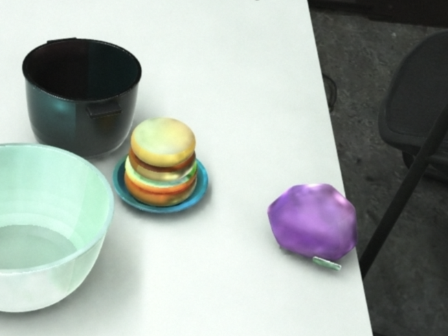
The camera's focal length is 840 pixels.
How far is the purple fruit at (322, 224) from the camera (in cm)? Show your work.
Actual span: about 8.3 cm
Opposite edges: (274, 200), (357, 241)
Span in pixels = sqrt((357 - 274)^2 + (241 - 200)^2) = 93 px
Distance = focal length * actual span / span in pixels = 840 * 8.3 / 93 = 75.0 cm
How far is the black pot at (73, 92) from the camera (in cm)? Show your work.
Actual span: about 11.1 cm
Opposite edges: (25, 88), (135, 107)
Span in pixels = sqrt((135 - 25)^2 + (107 - 88)^2) = 112 px
Distance = focal length * actual span / span in pixels = 840 * 11.1 / 112 = 83.2 cm
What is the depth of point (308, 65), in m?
1.032
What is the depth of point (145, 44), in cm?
104.2
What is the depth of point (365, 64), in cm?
253.0
